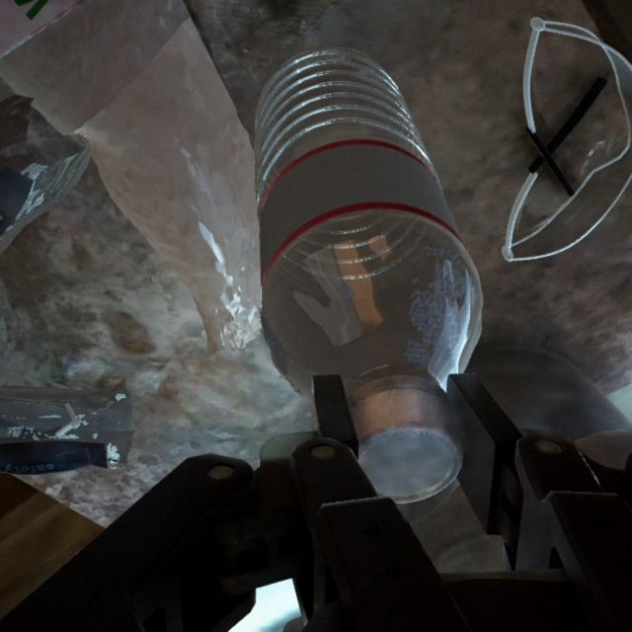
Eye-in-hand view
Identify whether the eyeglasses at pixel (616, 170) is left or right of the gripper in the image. right
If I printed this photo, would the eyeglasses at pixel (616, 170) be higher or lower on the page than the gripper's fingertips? higher
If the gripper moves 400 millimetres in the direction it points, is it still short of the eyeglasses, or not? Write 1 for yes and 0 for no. 0
